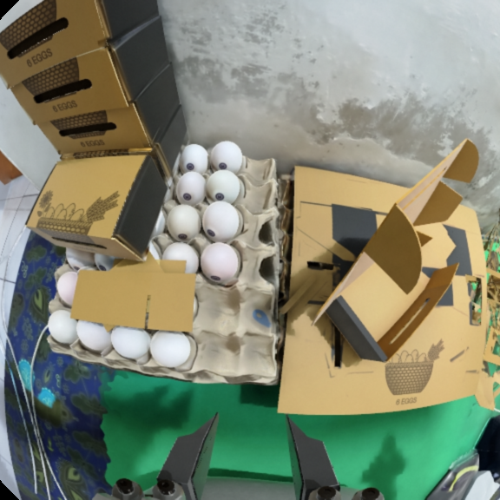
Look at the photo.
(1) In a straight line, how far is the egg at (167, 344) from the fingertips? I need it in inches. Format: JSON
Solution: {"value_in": 5}
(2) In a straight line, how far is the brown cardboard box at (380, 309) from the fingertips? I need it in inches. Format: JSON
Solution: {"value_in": 10}
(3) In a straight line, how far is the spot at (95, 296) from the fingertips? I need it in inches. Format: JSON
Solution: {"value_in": 8}
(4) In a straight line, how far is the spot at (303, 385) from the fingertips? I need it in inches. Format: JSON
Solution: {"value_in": 7}
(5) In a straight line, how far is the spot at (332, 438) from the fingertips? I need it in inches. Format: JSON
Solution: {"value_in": 16}
